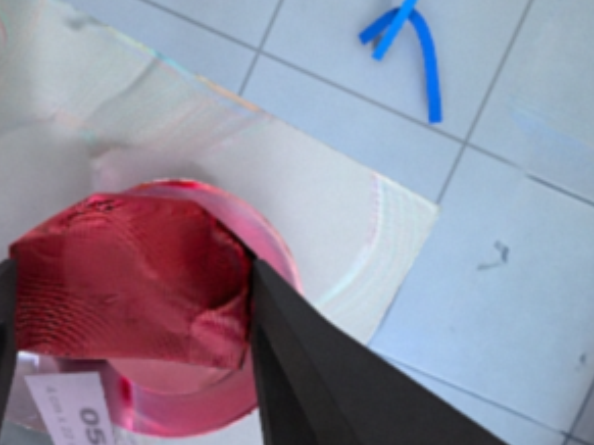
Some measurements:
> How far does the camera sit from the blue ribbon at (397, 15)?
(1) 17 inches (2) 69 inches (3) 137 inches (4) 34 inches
(4) 34 inches
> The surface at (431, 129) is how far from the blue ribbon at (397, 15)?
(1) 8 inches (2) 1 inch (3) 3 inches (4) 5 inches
(1) 8 inches
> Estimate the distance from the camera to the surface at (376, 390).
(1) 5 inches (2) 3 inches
(2) 3 inches
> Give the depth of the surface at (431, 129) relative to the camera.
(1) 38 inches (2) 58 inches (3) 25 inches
(1) 38 inches
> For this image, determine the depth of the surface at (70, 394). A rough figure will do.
5 inches
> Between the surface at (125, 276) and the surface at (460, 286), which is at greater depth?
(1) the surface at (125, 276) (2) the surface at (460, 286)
(2) the surface at (460, 286)
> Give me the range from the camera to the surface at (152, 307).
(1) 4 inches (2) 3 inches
(1) 4 inches
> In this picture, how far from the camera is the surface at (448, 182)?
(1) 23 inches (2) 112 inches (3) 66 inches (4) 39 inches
(4) 39 inches
